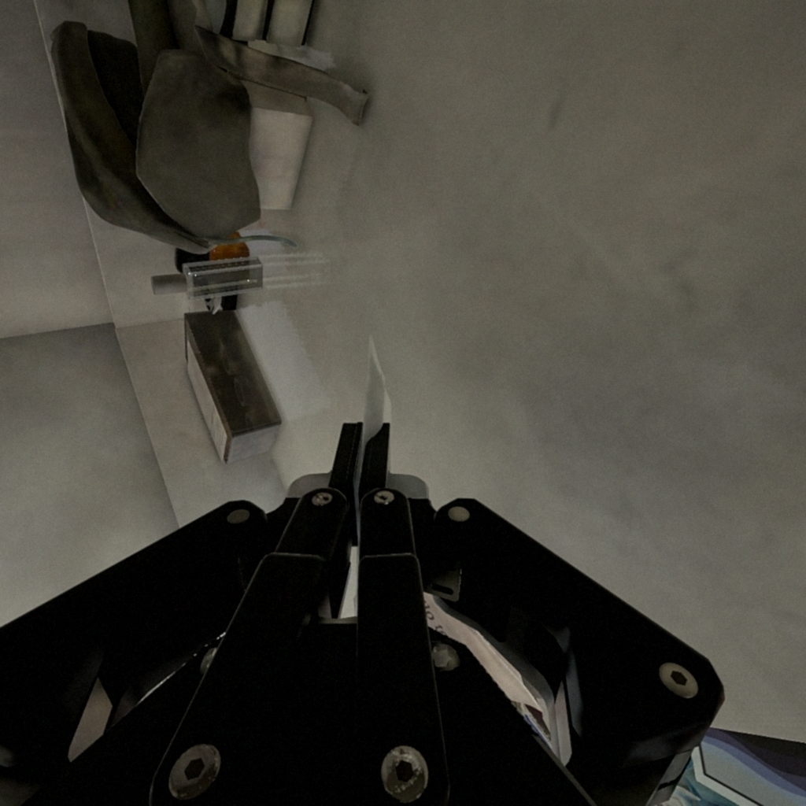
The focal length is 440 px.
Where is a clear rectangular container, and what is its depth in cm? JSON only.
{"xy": [223, 279], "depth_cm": 49.7}
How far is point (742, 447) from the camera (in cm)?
16.0
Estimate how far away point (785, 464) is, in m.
0.150
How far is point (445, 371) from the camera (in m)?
0.289
